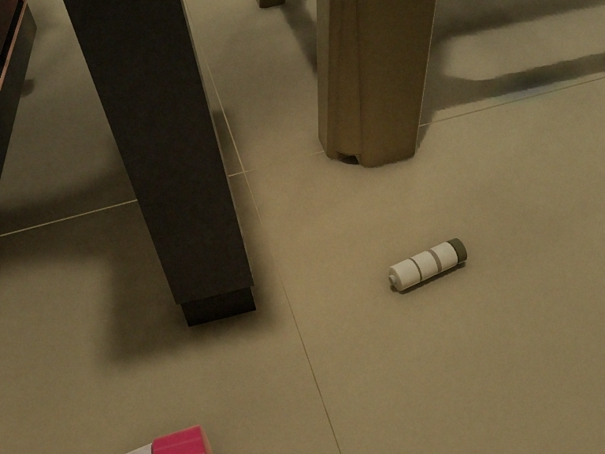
**Question:** I want the one farther from the camera, the battery @ (x=433, y=259) or the olive-brown stool @ (x=378, y=50).
**Answer:** the olive-brown stool

**Question:** What distance is pixel (x=444, y=450) from the camera at?
**Answer:** 11.1 inches

**Question:** nearer the camera? pixel (x=578, y=216) or pixel (x=342, y=426)
**Answer:** pixel (x=342, y=426)

**Question:** What's the camera's distance to pixel (x=548, y=432)?
**Answer:** 11.1 inches

**Question:** How much distance lies between pixel (x=548, y=432) and the battery @ (x=433, y=259), point to point?
**Answer:** 4.2 inches

**Question:** How far is the olive-brown stool @ (x=378, y=50) from pixel (x=133, y=13)?
**Answer:** 7.8 inches

**Question:** From the camera, how far is pixel (x=413, y=375)?
**Answer:** 12.4 inches

